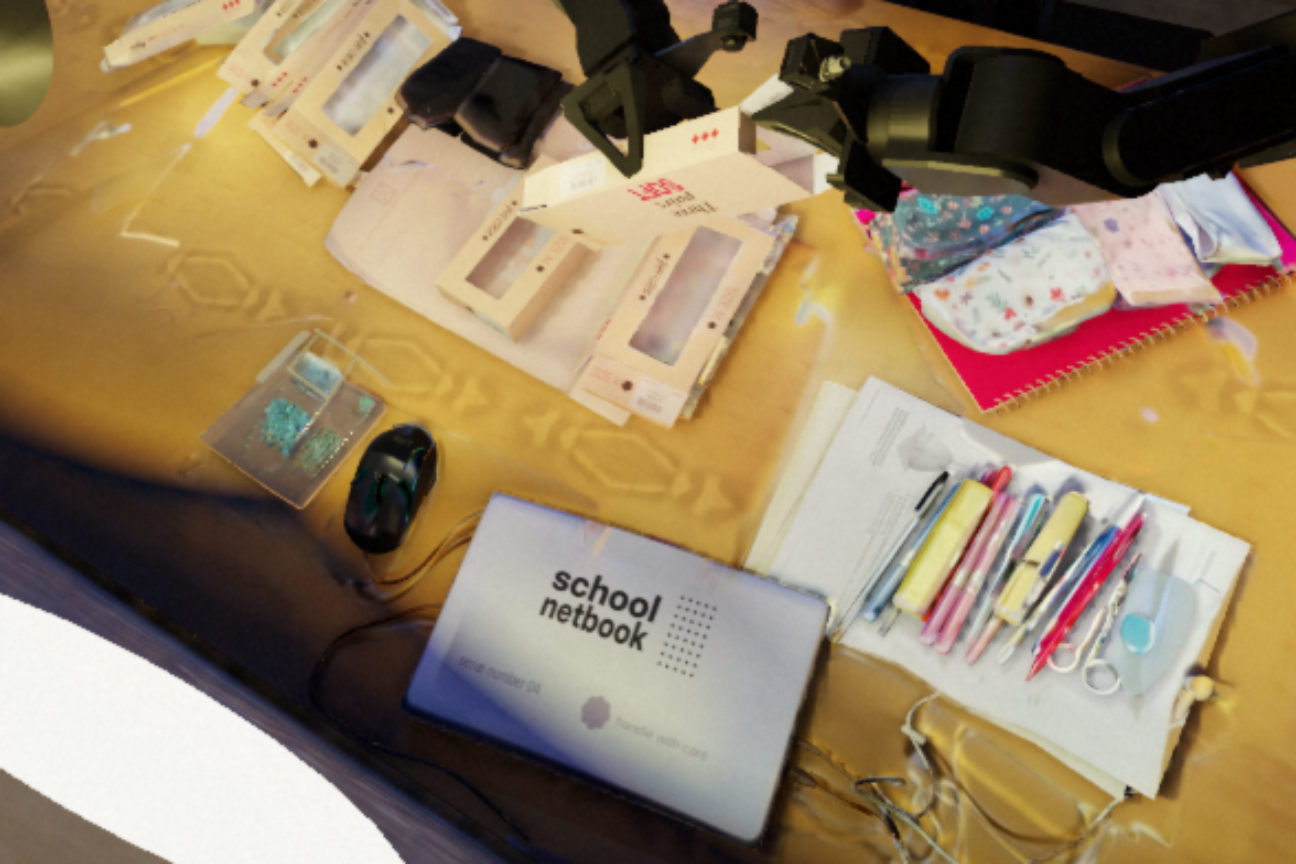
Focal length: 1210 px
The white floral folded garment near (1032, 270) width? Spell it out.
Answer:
eight centimetres
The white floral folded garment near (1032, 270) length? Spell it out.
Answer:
thirteen centimetres
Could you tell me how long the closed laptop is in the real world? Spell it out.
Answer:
thirty centimetres
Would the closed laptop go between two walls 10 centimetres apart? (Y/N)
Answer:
N
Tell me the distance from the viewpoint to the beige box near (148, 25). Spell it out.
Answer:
one hundred forty-three centimetres
